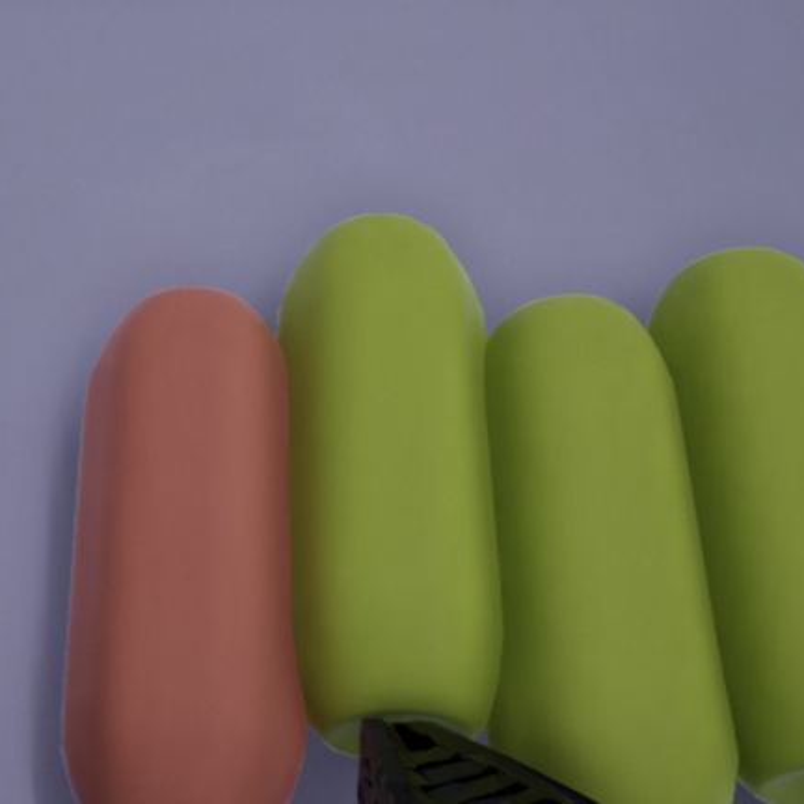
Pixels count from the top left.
is pixel <324, 562> on the gripper's right side yes
what's the side-to-side gap from the fingers to pixel <235, 361> About 0.8 centimetres right, I think.
Along the line the hand is pointing, how far ahead of the fingertips does pixel <235, 361> lie? Something like 2.2 centimetres.
